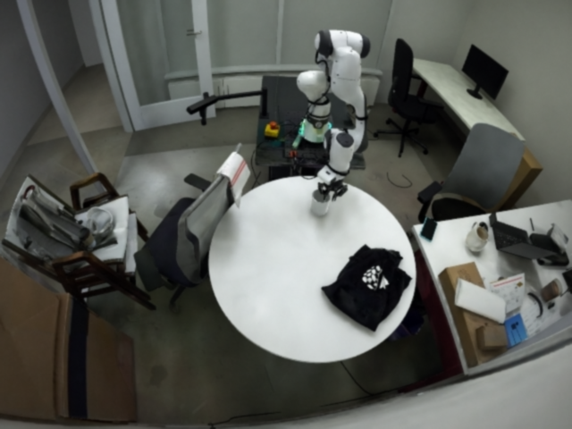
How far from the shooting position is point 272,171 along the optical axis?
2250 millimetres

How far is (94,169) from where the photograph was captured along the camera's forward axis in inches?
76.95

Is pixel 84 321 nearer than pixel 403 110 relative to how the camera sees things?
Yes

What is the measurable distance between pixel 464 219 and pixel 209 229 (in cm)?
133.6

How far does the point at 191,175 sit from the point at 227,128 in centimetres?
145.8

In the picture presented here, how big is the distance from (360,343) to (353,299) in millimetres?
172

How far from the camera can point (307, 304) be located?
107.5 cm

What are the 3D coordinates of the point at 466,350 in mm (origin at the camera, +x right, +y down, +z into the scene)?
(740, 557, 933)

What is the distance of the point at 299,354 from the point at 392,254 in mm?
577

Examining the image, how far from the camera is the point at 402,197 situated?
2466 millimetres

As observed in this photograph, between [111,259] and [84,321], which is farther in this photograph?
[111,259]

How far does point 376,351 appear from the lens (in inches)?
64.77

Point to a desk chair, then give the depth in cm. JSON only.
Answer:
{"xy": [487, 163], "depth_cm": 150.7}

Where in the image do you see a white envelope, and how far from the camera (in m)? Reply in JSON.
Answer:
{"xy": [487, 307], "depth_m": 0.977}

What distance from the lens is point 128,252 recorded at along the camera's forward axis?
1502 millimetres

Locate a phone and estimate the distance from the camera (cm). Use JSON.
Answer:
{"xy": [426, 229], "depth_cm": 132.0}

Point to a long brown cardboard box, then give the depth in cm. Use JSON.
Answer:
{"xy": [471, 275], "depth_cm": 109.0}

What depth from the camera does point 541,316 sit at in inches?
40.53

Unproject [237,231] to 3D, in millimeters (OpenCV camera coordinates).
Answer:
(-213, 76, 1257)

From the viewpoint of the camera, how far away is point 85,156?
1828 mm

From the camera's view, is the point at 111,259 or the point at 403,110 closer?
the point at 111,259
